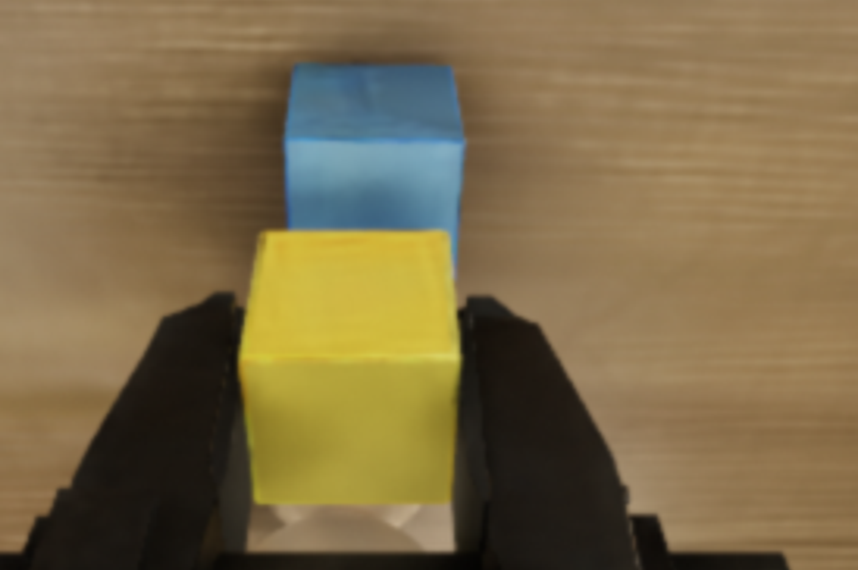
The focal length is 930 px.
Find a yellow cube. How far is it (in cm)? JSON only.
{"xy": [364, 377], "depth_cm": 12.1}
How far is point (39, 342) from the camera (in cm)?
21.4
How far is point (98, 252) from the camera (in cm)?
20.0
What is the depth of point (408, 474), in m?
0.13
